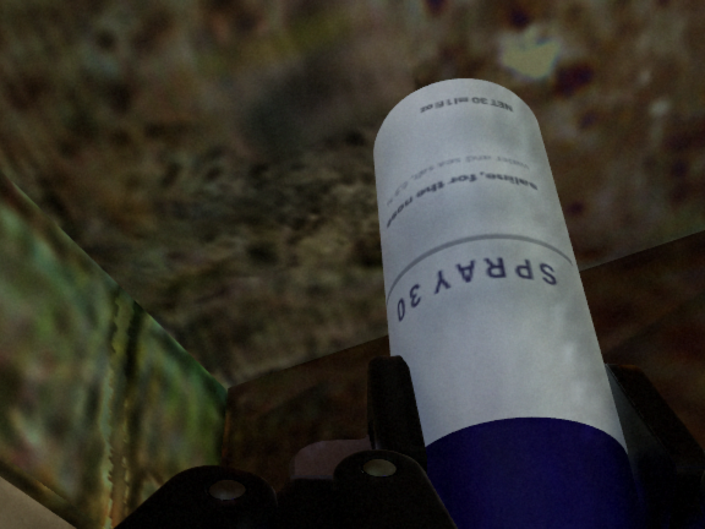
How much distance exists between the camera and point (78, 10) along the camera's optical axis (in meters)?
0.230

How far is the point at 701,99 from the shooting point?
0.251m

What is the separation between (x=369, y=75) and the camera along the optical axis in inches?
9.62

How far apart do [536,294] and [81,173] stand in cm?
15.6

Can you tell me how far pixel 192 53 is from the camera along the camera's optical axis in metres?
0.239

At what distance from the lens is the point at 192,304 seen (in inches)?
12.11

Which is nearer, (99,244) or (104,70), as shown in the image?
(104,70)

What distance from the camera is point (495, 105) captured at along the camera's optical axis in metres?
0.190

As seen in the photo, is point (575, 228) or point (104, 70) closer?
point (104, 70)

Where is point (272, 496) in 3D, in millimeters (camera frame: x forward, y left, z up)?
(114, 10, -28)

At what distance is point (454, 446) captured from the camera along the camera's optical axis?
0.461ft

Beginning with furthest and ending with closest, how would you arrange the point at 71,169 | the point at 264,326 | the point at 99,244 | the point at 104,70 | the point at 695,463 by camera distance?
the point at 264,326 → the point at 99,244 → the point at 71,169 → the point at 104,70 → the point at 695,463

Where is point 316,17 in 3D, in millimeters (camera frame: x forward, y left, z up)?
(232, 9, 60)

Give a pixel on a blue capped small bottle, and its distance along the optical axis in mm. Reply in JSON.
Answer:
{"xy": [474, 257], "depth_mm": 162}

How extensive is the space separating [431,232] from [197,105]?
0.104 meters

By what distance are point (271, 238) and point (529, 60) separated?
0.093 metres

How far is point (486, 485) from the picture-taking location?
134mm
